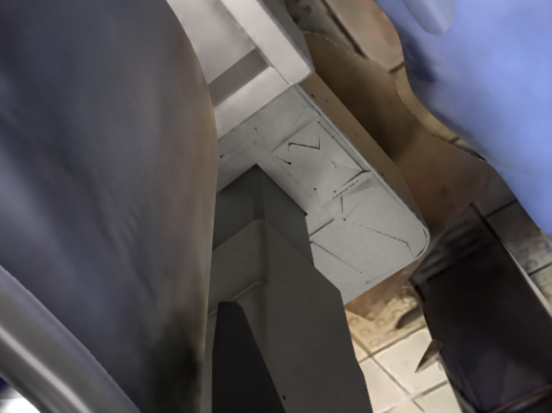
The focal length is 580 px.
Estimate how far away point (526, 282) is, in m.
1.123
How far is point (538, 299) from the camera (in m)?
1.082
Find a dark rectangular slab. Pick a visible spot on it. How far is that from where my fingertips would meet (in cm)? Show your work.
Where the fingertips would meet: pixel (198, 338), depth ≈ 9.2 cm
Dark rectangular slab: pixel (490, 315), depth ≈ 112.1 cm
Ahead = object depth − fingertip depth = 112.1 − 9.2 = 102.9 cm
Right of the fingertips ≈ 48.0 cm
Down from the fingertips ≈ 24.7 cm
Distance = √(ahead² + right² + down²) = √(102.9² + 48.0² + 24.7²) = 116.2 cm
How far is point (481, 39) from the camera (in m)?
0.203
